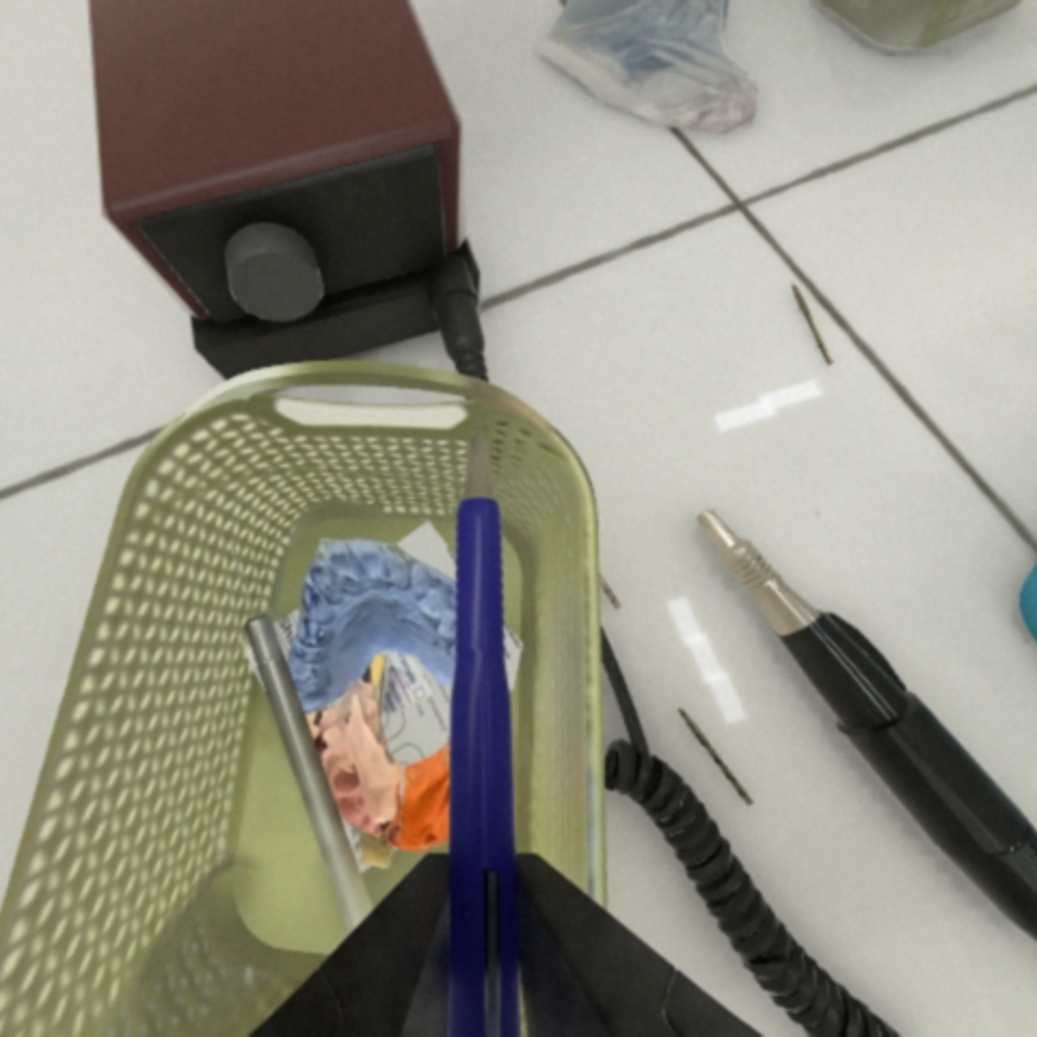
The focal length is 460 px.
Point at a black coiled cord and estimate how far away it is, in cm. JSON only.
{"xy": [802, 992], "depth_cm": 14.1}
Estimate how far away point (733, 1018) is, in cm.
4.0
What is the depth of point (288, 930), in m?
0.17
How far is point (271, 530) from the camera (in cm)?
19.5
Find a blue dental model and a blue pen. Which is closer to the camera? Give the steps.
Blue dental model: at (340, 614), depth ≈ 16.3 cm
Blue pen: at (480, 752), depth ≈ 7.6 cm
Comparison: 7.6 < 16.3
Answer: blue pen
